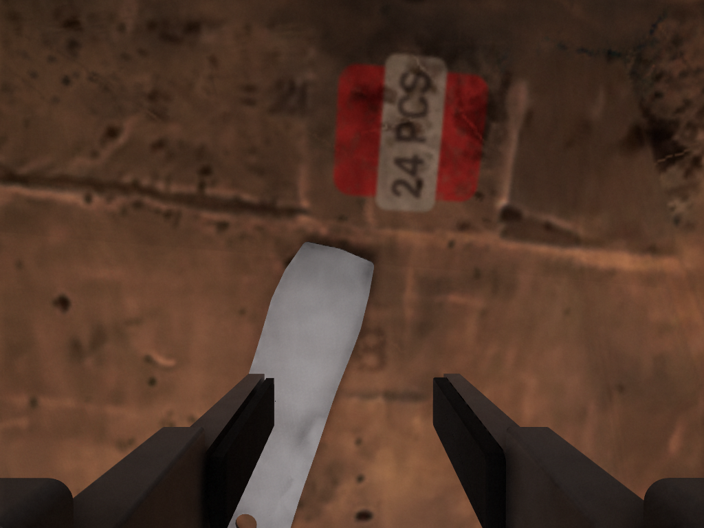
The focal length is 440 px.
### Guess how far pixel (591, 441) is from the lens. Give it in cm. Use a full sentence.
The distance between the camera and pixel (591, 441) comes out to 16.0 centimetres.

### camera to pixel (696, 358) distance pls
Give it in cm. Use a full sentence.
The z-distance from the camera to pixel (696, 358) is 15.6 centimetres.

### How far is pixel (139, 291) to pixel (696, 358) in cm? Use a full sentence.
The actual distance between pixel (139, 291) and pixel (696, 358) is close to 19.3 centimetres.

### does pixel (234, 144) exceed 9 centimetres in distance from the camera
Yes.

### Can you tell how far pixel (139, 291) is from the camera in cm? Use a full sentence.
From where the picture was taken, pixel (139, 291) is about 14.8 centimetres away.

